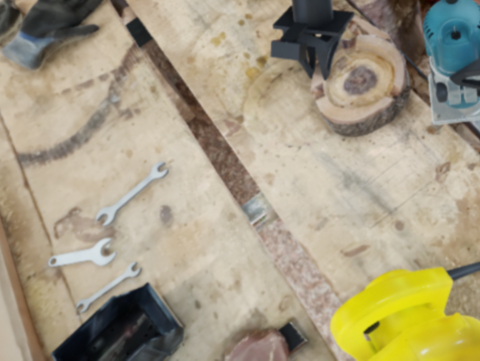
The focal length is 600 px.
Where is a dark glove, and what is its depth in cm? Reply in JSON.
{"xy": [39, 33], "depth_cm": 114.7}
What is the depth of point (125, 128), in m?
1.044
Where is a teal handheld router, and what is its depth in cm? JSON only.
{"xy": [445, 36], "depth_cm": 66.4}
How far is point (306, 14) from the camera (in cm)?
83.9
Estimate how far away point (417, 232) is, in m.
0.826
